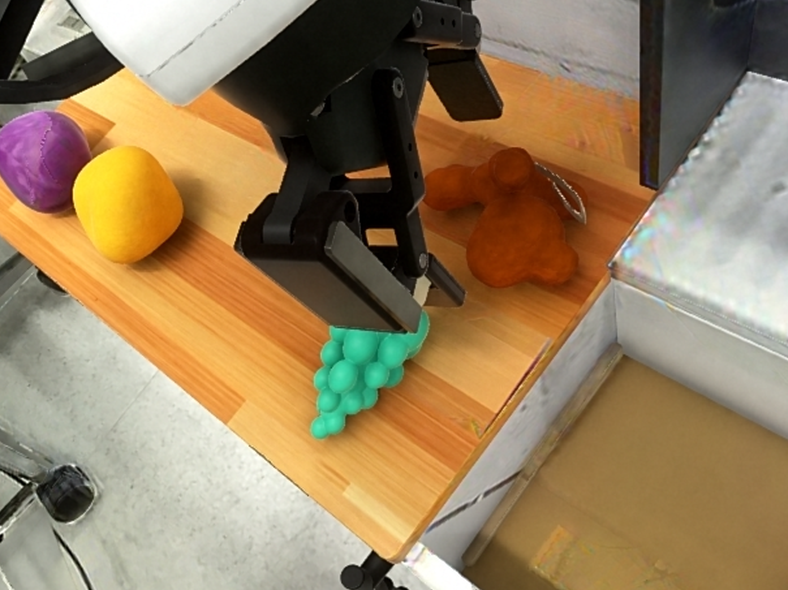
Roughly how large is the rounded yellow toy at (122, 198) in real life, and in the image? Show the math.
Real span ≈ 6.2 cm
Edge pixels: (95, 157), (156, 248)
Span in pixels = √((156 - 95)² + (248 - 157)²) = 110 px
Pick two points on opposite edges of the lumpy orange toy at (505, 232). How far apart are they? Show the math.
Real span ≈ 6.0 cm
Edge pixels: (503, 149), (507, 287)
Span in pixels = √((507 - 503)² + (287 - 149)²) = 138 px
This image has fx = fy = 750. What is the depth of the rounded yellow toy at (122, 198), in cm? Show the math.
Depth = focal length × real span / span in pixels = 750 × 6.2 / 110 = 42.3 cm
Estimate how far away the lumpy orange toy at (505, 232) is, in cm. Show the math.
Depth = focal length × real span / span in pixels = 750 × 6.0 / 138 = 32.6 cm
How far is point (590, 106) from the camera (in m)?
0.37
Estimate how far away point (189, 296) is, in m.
0.41
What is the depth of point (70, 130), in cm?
45.9
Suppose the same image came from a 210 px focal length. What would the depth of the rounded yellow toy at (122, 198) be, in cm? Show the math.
Depth = focal length × real span / span in pixels = 210 × 6.2 / 110 = 11.8 cm
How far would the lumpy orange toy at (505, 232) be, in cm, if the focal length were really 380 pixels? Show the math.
Depth = focal length × real span / span in pixels = 380 × 6.0 / 138 = 16.5 cm
